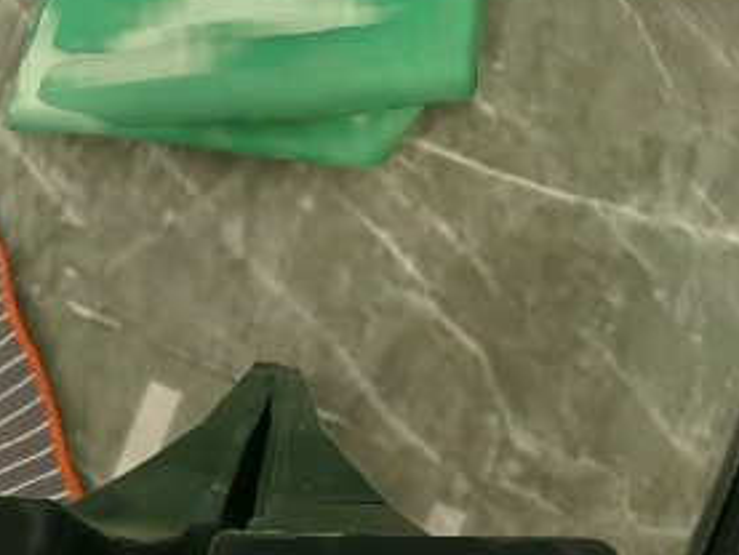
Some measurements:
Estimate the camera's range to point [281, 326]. around 195 millimetres
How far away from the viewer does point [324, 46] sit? around 191 millimetres
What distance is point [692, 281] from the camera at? around 207 millimetres
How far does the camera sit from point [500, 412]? around 196 millimetres
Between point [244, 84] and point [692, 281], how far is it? around 139 millimetres
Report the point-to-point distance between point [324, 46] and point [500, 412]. around 108 millimetres
